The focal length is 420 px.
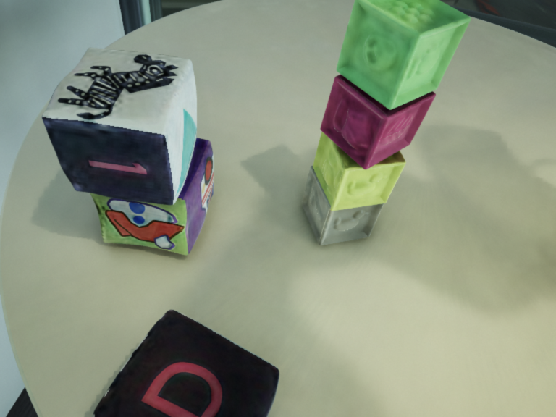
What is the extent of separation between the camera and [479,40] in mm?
742

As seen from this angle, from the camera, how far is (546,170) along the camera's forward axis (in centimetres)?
52.6

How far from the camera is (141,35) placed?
24.54 inches

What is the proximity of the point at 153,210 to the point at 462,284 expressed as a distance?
288mm

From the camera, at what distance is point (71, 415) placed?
0.290 m

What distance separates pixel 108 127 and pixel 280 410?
22.7 cm

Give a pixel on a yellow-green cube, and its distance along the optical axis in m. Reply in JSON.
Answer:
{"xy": [347, 182], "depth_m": 0.347}

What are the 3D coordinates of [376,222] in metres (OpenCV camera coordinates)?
(0.102, 0.015, 0.437)

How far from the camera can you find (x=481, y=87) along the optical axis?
2.093ft

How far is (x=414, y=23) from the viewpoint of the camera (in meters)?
0.263

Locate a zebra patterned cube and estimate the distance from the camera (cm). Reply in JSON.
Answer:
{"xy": [142, 137], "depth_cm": 25.6}

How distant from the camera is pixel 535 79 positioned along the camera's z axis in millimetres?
675

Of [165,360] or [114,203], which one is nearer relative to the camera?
[165,360]

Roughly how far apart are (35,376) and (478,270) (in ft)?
1.278

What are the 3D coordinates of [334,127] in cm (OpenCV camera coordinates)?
(4.5, -6.6, 34.1)

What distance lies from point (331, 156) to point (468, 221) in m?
0.194

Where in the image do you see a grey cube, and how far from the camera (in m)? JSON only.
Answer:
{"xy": [353, 218], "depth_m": 0.395}

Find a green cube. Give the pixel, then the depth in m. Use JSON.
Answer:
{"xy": [397, 45], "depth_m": 0.265}

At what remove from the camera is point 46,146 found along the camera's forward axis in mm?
454

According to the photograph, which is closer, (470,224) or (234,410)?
(234,410)

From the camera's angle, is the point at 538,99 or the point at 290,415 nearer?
the point at 290,415
